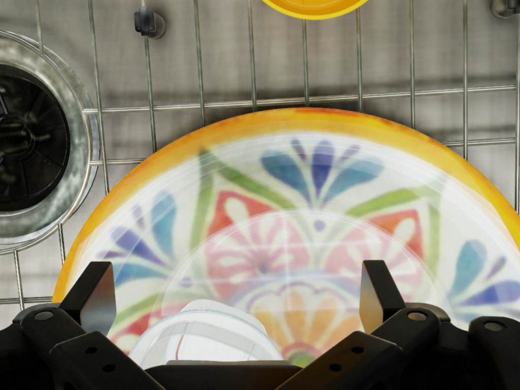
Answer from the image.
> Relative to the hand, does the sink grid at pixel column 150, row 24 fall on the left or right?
left
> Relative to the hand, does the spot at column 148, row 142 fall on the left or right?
left
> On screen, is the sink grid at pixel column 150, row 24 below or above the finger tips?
In the photo, the sink grid at pixel column 150, row 24 is above the finger tips.
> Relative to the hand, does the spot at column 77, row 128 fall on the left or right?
left
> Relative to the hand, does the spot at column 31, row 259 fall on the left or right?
left
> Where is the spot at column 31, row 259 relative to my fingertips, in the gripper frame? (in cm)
Move 12.7 centimeters to the left, 4.8 centimeters down and 12.5 centimeters forward.
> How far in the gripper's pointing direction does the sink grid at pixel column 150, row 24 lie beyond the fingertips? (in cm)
Estimated 11.1 centimeters.
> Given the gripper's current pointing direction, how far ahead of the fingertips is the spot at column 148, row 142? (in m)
About 0.132 meters along the axis.
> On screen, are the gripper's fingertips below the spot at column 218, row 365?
No.
